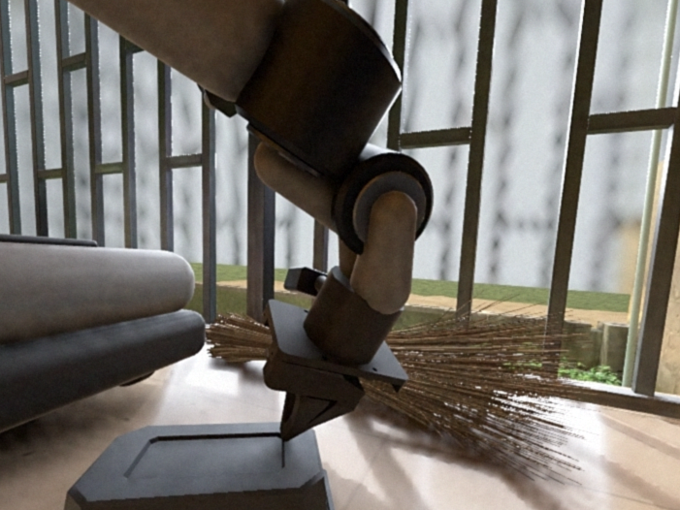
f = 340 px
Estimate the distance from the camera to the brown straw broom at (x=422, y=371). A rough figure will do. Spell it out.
Forty-one centimetres
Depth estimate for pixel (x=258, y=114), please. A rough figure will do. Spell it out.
Fifteen centimetres
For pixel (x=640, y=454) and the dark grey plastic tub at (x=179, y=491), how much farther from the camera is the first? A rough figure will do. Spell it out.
Seventeen centimetres
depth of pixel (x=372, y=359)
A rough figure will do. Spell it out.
Twenty-three centimetres
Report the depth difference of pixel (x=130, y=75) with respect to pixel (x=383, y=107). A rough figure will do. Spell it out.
Eighty-one centimetres
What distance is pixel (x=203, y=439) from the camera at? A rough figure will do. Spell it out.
Twenty-six centimetres
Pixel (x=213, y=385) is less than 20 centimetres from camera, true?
No
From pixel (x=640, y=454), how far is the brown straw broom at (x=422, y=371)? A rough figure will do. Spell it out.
Twenty-seven centimetres
